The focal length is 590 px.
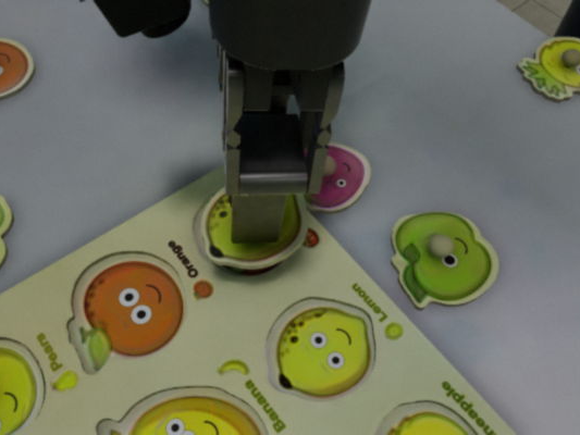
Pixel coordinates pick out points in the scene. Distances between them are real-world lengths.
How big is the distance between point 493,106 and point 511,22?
84 mm

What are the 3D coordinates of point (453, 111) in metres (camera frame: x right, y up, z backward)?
(0.101, 0.066, -0.367)

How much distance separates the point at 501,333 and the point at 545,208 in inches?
3.30

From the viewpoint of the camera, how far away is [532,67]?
38.5 centimetres

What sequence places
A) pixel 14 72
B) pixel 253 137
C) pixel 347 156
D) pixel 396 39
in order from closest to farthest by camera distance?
1. pixel 253 137
2. pixel 347 156
3. pixel 14 72
4. pixel 396 39

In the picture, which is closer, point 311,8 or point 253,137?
point 311,8

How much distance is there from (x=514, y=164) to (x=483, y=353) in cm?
12.1

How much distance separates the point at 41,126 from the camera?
349mm

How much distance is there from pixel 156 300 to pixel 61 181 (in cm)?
9.7

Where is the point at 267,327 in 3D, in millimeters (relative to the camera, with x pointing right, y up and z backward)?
(-11, -53, -281)

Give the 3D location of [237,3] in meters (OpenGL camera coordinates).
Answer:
(-0.012, 0.048, -0.132)

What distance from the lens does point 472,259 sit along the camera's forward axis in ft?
1.009

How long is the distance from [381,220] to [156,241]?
122 millimetres

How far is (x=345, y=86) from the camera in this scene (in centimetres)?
37.5

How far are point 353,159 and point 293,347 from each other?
11.8 centimetres

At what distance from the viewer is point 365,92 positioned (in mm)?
373

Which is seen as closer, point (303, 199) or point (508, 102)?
point (303, 199)

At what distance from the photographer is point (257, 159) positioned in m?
0.193

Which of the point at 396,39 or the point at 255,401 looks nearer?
the point at 255,401

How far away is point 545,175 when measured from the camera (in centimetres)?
34.3

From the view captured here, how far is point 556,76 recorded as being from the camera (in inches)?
15.00

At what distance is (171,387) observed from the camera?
0.264 m

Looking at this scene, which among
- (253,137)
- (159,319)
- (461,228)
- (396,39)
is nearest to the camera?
(253,137)
